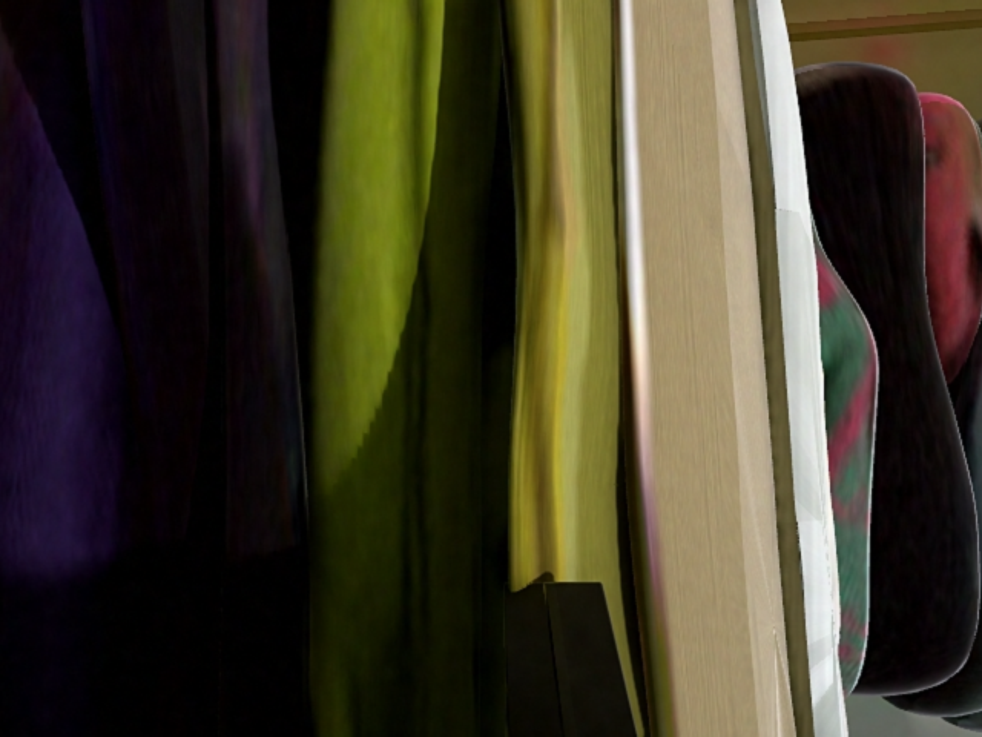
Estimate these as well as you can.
Distance from the fingertips to the spot at <166, 169>: 3.0 inches.
Along the gripper's own axes, the spot at <404, 300> is offset from the fingertips by 0.7 inches left, 1.5 inches up and 0.9 inches forward.
The lateral correction needed for the spot at <833, 637> is to the right.
In this image, the depth of the spot at <833, 637> is roughly 9.7 inches.
